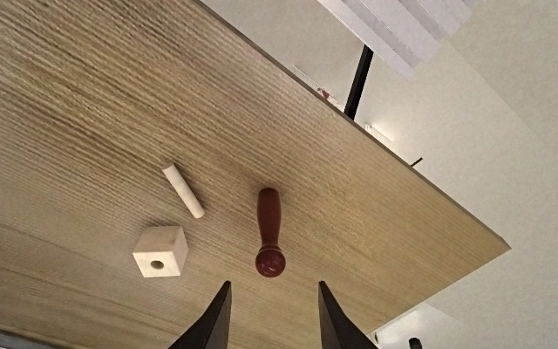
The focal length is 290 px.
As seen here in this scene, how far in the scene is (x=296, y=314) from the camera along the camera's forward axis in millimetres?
319

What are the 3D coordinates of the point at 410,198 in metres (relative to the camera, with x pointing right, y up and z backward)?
(0.104, -0.019, -0.233)

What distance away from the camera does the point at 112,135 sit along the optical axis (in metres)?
0.197

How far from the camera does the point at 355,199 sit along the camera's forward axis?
232 mm

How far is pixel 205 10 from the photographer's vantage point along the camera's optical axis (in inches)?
6.22

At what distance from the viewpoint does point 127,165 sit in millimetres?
210

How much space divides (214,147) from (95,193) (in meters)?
0.102

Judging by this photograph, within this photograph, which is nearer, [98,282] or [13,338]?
[98,282]

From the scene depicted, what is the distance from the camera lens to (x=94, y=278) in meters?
0.279

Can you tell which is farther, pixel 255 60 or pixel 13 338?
pixel 13 338

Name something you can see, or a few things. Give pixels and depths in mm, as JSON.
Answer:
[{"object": "light wooden block", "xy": [169, 249], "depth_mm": 221}, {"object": "wooden dowel", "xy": [189, 195], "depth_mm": 217}, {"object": "dark red wooden peg", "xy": [266, 262], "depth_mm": 167}]

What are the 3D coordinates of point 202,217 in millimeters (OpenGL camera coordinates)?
(-62, -35, -239)

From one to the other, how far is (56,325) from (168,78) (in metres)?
0.318

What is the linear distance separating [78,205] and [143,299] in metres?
0.125

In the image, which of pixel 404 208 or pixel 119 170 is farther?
pixel 404 208

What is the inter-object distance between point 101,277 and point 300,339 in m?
0.228

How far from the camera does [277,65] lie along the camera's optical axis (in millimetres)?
178

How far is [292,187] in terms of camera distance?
22.4 centimetres
